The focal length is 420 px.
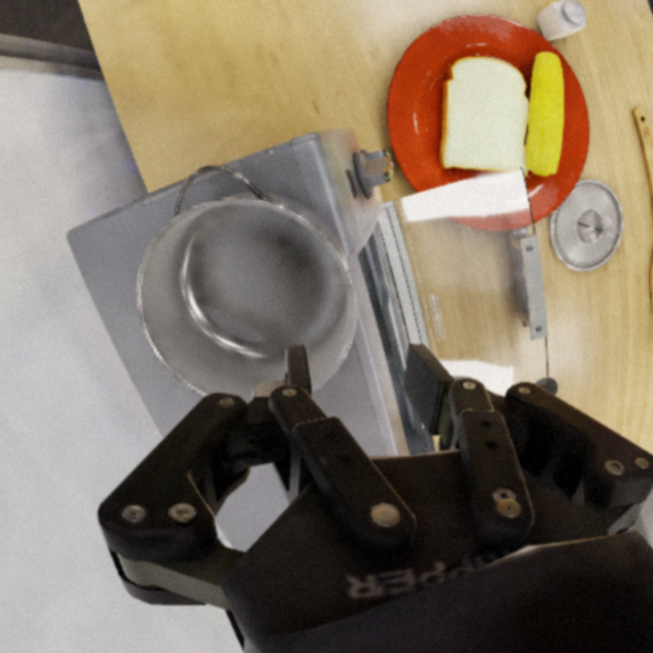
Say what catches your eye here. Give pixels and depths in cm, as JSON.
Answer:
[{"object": "yellow corn", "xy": [542, 132], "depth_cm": 39.1}, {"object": "white bread slice", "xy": [470, 114], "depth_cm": 40.9}, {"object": "silver pot lid", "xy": [578, 219], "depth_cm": 46.2}]

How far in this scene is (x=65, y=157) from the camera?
0.415 meters

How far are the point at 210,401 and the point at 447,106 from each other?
0.427m

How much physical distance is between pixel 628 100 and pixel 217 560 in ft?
2.080

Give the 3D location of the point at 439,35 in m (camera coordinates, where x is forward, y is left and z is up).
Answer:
(0.374, -0.135, 0.316)

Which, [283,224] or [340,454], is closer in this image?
[340,454]

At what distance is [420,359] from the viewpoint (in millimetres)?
157

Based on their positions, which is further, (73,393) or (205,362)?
(73,393)

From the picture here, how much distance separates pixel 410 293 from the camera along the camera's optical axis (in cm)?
45.2

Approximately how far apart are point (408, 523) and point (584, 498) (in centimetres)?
5.5

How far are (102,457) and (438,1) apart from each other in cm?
62.8

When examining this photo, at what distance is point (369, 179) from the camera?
289 mm

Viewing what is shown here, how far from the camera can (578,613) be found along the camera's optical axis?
0.100 feet

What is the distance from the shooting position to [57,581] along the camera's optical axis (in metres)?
0.264

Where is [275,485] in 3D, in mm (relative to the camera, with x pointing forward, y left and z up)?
(340, 41, -136)

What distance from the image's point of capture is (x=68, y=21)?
101.8 centimetres

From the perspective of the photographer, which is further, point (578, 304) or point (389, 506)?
point (578, 304)

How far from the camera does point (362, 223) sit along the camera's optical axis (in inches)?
11.12
